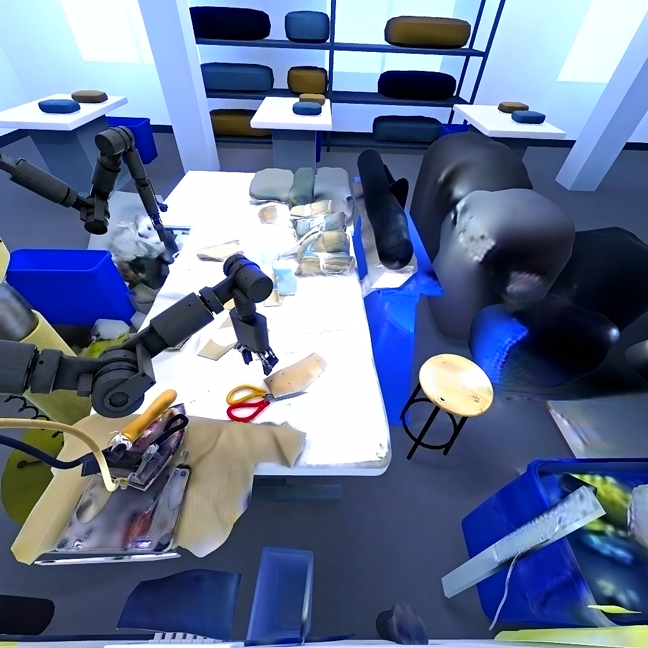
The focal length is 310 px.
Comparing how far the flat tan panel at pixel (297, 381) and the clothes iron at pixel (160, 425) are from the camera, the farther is the flat tan panel.
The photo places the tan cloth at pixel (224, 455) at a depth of 74 cm.
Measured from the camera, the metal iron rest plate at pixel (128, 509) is 66 cm away.
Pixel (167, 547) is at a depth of 62 cm.
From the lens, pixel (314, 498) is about 134 cm away.
